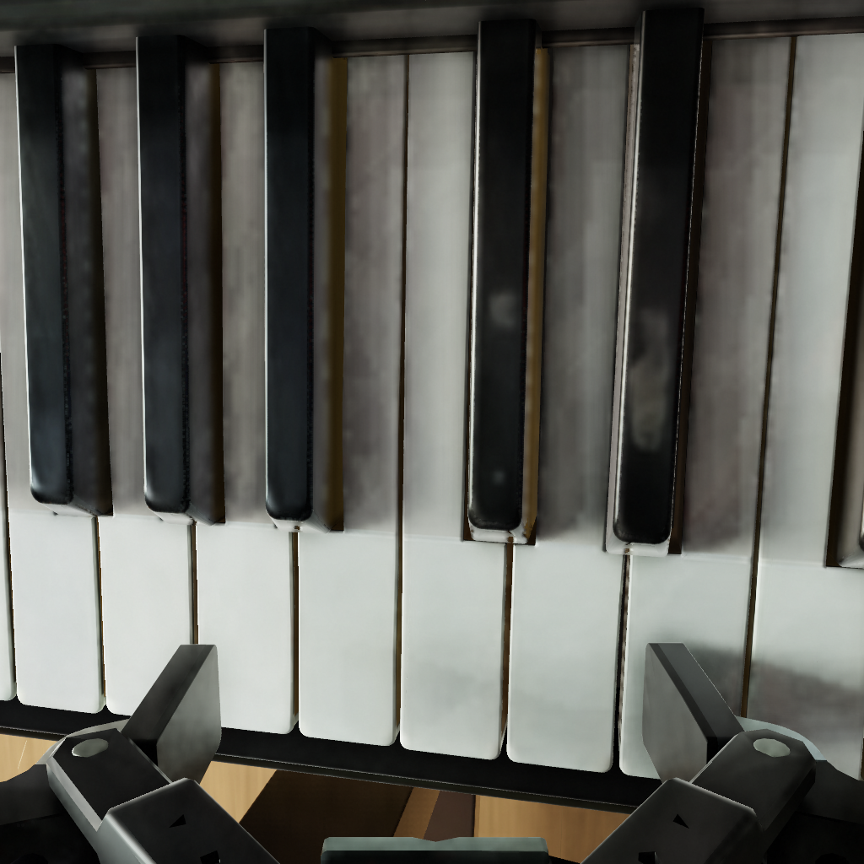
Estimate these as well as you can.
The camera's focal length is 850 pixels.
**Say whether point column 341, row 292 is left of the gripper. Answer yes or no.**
Yes

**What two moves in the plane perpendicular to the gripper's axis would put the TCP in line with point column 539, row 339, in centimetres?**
Right 2.3 centimetres, then up 6.9 centimetres

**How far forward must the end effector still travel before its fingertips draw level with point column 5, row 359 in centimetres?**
2.1 centimetres

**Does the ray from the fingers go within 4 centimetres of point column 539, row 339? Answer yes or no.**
No

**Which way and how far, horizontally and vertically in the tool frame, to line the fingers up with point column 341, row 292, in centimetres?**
Left 1.9 centimetres, then up 7.9 centimetres

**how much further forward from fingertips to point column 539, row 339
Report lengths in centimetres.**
1.1 centimetres

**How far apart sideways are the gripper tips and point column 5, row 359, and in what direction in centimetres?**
Left 9.7 centimetres

